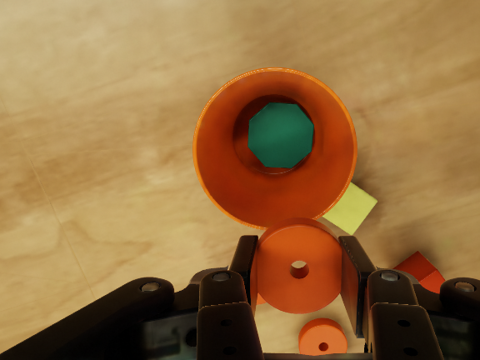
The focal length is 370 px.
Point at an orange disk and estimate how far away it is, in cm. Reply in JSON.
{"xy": [297, 232], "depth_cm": 13.9}
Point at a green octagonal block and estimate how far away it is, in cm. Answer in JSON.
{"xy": [277, 123], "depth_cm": 21.2}
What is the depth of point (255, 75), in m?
0.169
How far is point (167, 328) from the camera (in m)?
0.096
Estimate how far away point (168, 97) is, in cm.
24.8
